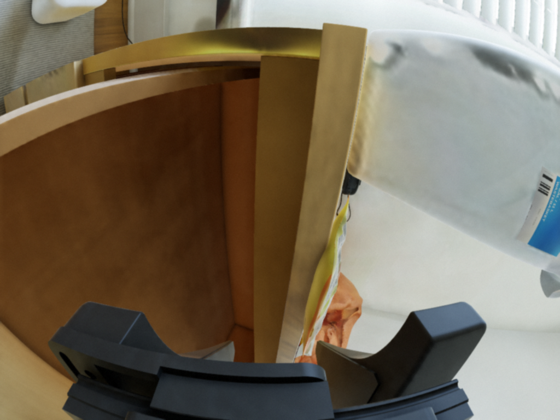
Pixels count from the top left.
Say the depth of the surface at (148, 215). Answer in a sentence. Looking through the camera, the surface at (148, 215) is about 283 millimeters away.
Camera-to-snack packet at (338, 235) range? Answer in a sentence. The depth of the snack packet at (338, 235) is 177 millimeters.
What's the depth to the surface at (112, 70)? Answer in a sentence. The distance between the lens and the surface at (112, 70) is 184 millimeters.
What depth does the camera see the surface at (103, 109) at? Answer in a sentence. The estimated depth of the surface at (103, 109) from the camera is 94 millimeters.
